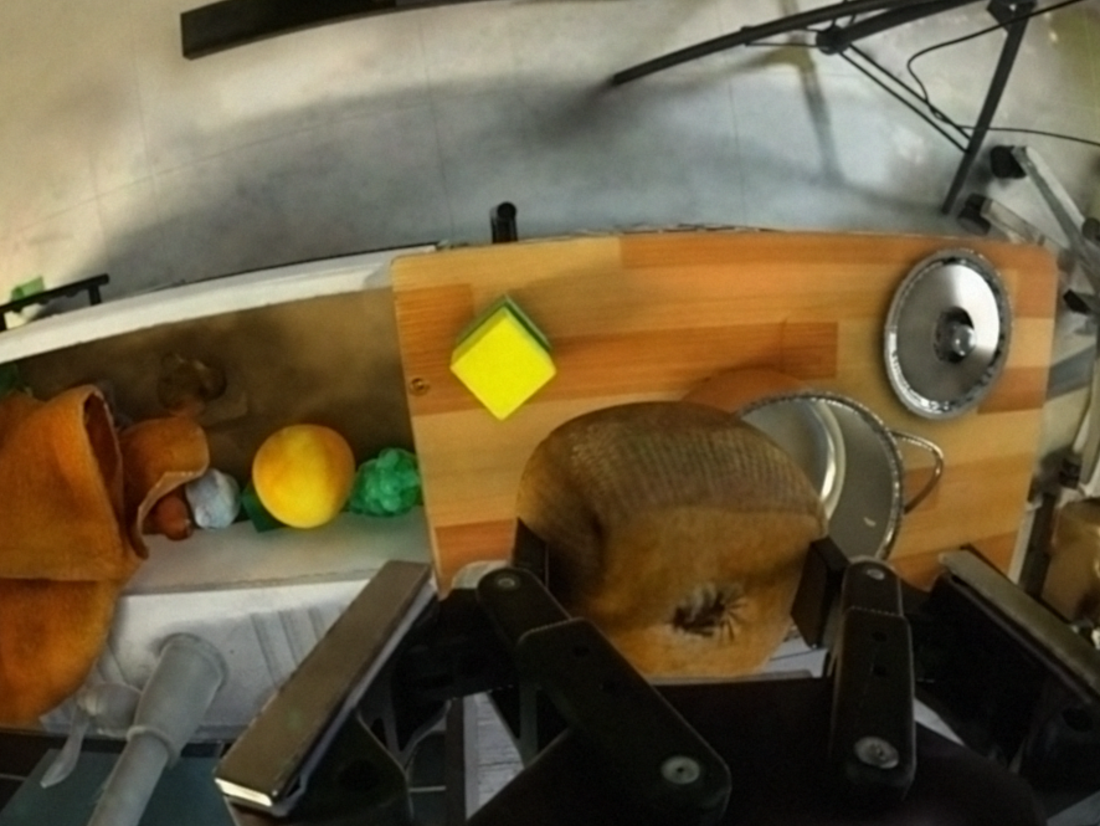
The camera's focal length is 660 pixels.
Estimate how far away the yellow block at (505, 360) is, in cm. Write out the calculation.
True size ≈ 3.1 cm
Edges: (472, 391), (531, 337)
Size in pixels = sqrt((531 - 472)^2 + (391 - 337)^2) = 80 px
Depth = focal length * true size / size in pixels = 660 * 3.1 / 80 = 25.6 cm
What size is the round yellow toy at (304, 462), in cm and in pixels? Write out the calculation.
True size ≈ 6.0 cm
Edges: (304, 425), (304, 526)
Size in pixels = 526 - 425 = 101 px
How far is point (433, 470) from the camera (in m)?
0.32
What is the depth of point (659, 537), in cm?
12.8
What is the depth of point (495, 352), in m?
0.24
